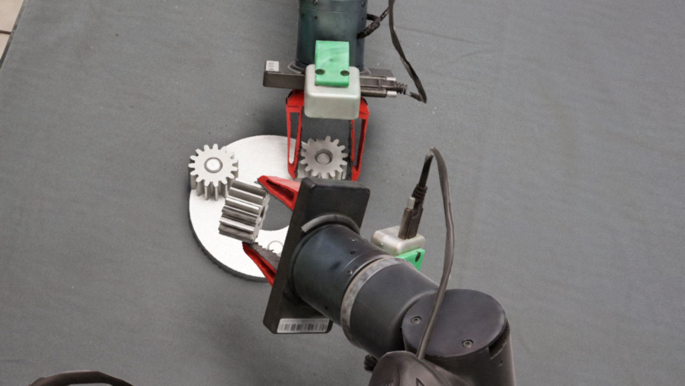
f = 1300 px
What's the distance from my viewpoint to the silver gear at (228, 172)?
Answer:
42.8 inches from the camera.
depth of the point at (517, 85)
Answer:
46.9 inches, roughly.
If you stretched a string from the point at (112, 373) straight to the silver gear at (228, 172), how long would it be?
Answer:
Around 7.5 inches, point to point.
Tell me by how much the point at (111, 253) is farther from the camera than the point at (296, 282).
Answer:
Depth difference is 9.0 inches.
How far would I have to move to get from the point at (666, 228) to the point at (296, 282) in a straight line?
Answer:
That's roughly 16.5 inches.
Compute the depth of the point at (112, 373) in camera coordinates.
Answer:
It's 40.6 inches away.
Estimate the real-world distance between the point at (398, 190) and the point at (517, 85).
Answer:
The distance is about 6.3 inches.
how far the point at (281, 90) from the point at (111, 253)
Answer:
Roughly 8.5 inches.
